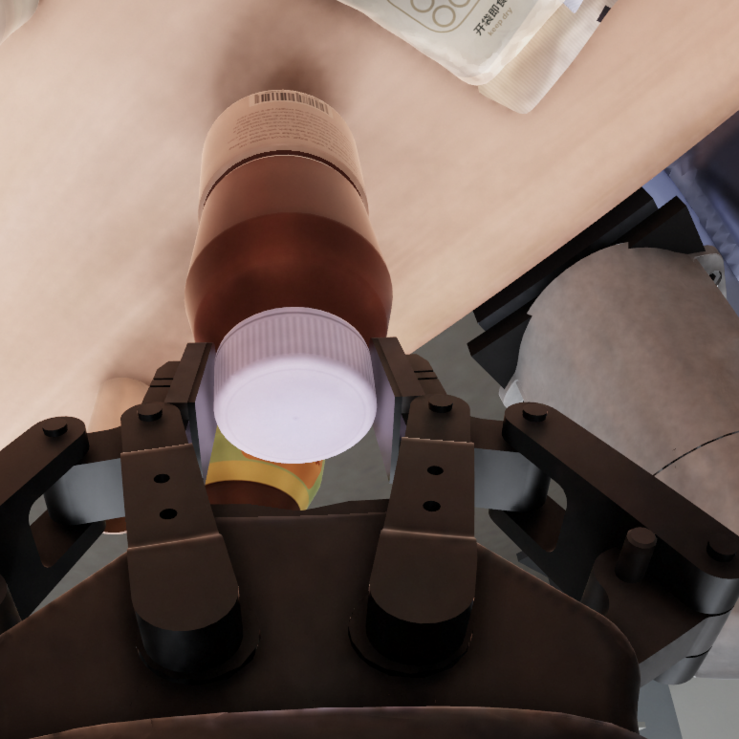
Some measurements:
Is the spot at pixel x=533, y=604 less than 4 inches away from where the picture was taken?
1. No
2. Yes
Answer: 2
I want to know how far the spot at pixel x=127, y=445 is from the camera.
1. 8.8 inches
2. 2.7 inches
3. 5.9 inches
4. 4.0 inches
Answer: 4
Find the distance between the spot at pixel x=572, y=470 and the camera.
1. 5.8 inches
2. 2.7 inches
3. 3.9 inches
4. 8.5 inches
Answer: 3
